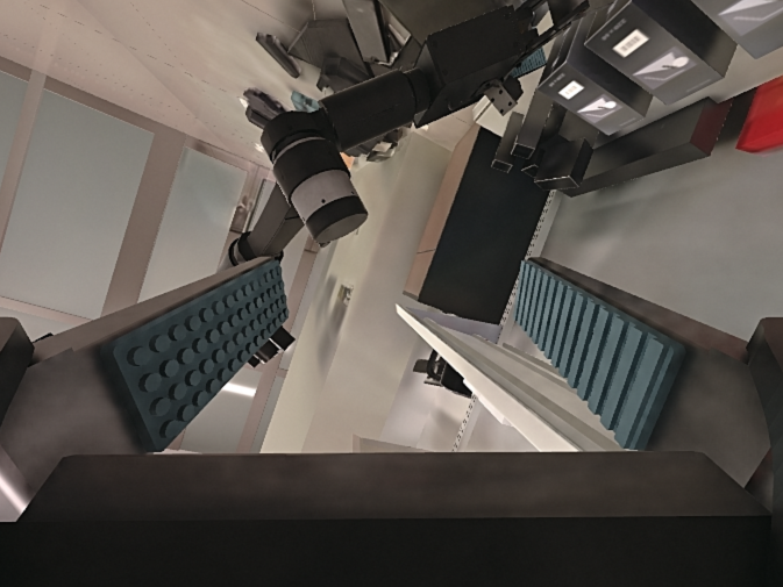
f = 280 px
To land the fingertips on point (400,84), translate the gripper 0.3 cm left, 12.7 cm up and 21.7 cm forward.
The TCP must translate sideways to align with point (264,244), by 17.0 cm left.
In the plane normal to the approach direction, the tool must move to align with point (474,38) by 6.4 cm right and 16.2 cm up.
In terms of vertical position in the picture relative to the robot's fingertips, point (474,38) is further up.
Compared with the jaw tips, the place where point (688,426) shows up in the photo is lower.
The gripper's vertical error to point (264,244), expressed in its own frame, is 2.6 cm down.
